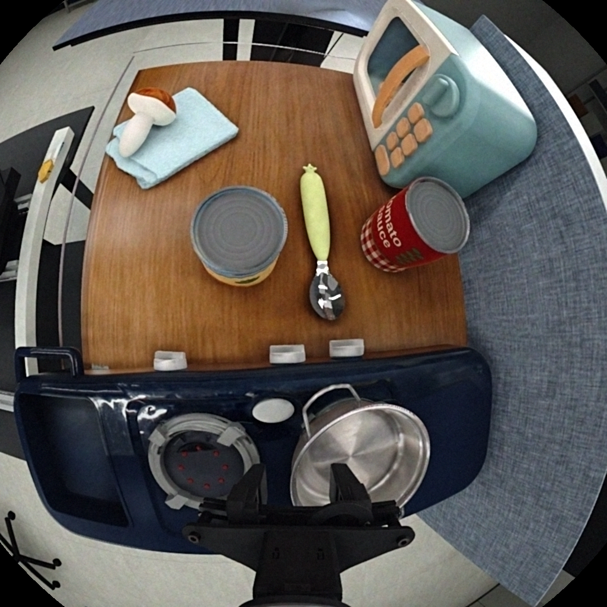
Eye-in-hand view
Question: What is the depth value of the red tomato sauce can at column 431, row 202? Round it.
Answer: 7 inches

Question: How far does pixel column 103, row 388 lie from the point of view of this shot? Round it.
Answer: 6 inches

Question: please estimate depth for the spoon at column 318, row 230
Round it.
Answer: 9 inches

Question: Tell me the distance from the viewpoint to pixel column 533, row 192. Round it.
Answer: 7 inches

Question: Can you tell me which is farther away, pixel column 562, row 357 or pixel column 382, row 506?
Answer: Pixel column 562, row 357

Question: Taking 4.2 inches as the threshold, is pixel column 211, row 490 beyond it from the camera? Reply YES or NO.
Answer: YES

